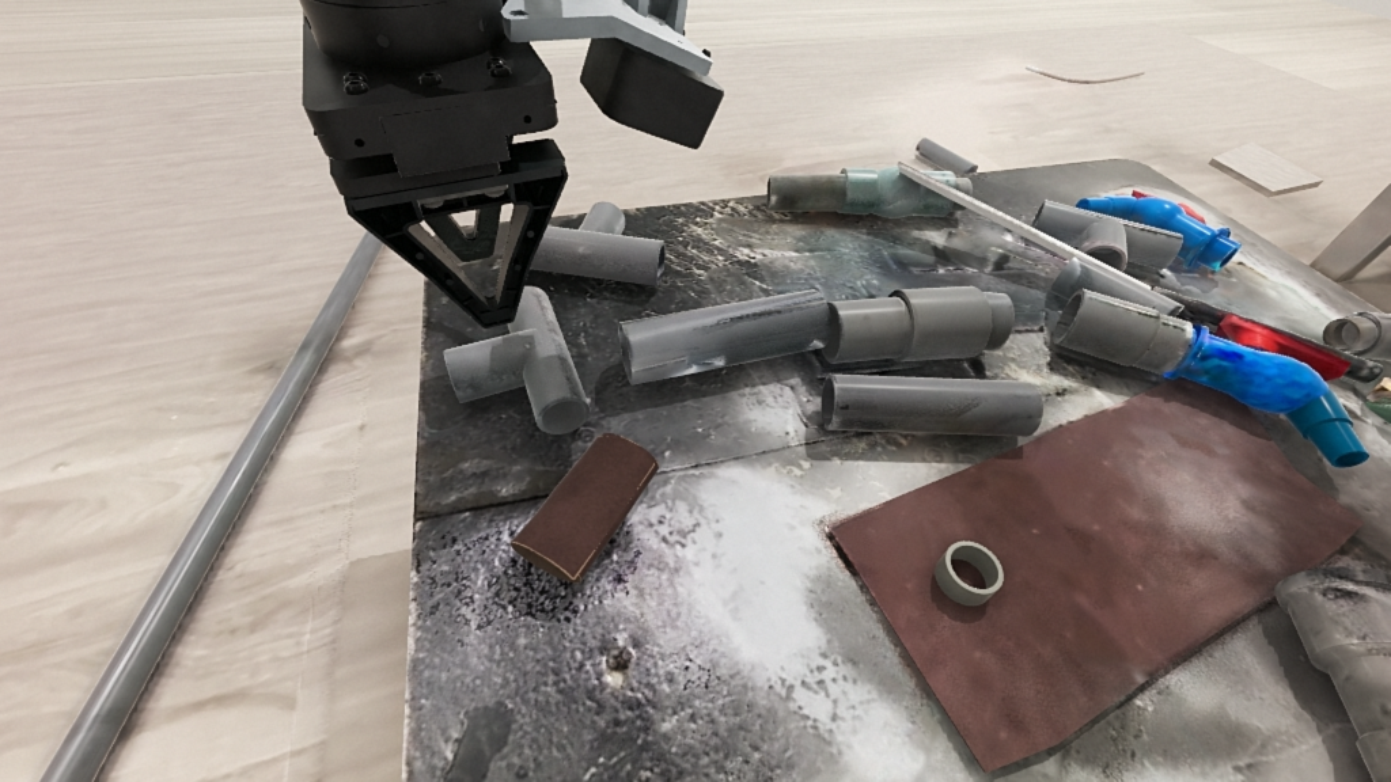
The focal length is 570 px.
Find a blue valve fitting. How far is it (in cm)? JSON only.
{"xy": [1107, 331], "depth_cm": 30.2}
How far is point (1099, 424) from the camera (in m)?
0.29
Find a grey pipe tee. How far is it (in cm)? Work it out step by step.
Location: (554, 413)
Opposite edges: (456, 394), (569, 351)
Apparent span = √((569 − 456)² + (394 − 351)²) = 121 px
Physical span ≈ 5.5 cm
Depth = focal length × physical span / apparent span = 570 × 5.5 / 121 = 25.9 cm
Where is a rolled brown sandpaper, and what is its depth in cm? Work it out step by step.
Location: (606, 481)
Opposite edges: (541, 568), (630, 441)
Apparent span = √((630 − 541)² + (568 − 441)²) = 155 px
Physical span ≈ 6.2 cm
Depth = focal length × physical span / apparent span = 570 × 6.2 / 155 = 22.8 cm
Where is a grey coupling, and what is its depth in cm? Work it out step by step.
Location: (889, 336)
Opposite edges: (915, 289), (919, 359)
Apparent span = √((919 − 915)² + (359 − 289)²) = 70 px
Physical span ≈ 3.7 cm
Depth = focal length × physical span / apparent span = 570 × 3.7 / 70 = 30.1 cm
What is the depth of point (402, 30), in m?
0.16
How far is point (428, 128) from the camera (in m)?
0.16
